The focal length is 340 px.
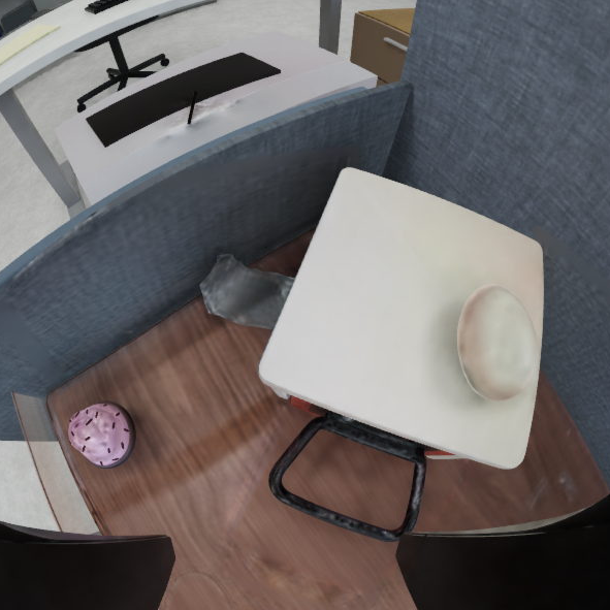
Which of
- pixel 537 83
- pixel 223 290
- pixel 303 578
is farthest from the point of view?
pixel 223 290

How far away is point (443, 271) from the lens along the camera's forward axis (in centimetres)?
18.1

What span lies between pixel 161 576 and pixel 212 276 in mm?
222

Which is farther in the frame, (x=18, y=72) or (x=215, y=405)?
(x=18, y=72)

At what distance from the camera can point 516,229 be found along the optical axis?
0.770 ft

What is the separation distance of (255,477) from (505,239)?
23.4 centimetres

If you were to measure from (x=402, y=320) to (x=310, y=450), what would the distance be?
12.5 centimetres

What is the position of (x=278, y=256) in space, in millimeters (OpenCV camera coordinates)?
(-23, -43, 298)

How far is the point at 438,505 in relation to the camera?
21.6 cm

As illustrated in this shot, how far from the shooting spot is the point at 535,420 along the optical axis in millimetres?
244

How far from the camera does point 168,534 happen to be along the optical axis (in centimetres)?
19.8

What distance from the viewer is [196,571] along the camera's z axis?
0.616 ft

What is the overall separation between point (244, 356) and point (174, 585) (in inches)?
7.55

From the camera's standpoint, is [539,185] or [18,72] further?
[18,72]

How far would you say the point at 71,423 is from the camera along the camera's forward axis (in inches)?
7.29

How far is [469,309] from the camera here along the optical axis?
0.15 metres

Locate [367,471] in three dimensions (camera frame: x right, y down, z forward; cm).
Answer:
(4.8, 12.0, 22.7)
